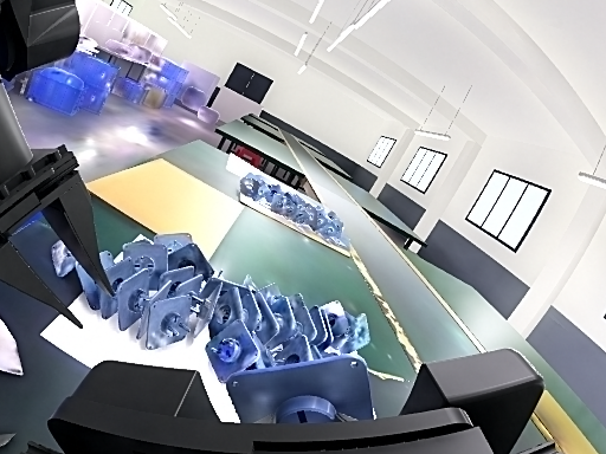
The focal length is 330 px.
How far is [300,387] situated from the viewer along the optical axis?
13.7cm

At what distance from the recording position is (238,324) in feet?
1.30

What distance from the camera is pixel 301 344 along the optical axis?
41.5 cm

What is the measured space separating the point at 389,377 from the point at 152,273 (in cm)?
45.2

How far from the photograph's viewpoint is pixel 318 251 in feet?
3.33

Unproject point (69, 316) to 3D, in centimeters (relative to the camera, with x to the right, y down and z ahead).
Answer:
(-14.4, 5.8, 16.4)

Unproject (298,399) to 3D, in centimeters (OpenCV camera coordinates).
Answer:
(-0.1, 7.9, 13.7)

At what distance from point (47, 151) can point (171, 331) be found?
25.7 centimetres

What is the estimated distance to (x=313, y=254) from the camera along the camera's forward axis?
37.61 inches

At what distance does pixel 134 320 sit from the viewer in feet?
1.18

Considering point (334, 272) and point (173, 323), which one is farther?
point (334, 272)

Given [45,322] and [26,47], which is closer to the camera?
[26,47]

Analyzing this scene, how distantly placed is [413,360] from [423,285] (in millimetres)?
734

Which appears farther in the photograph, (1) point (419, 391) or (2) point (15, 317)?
(2) point (15, 317)

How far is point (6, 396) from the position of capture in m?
0.17

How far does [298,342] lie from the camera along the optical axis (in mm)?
421

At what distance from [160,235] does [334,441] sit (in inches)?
20.72
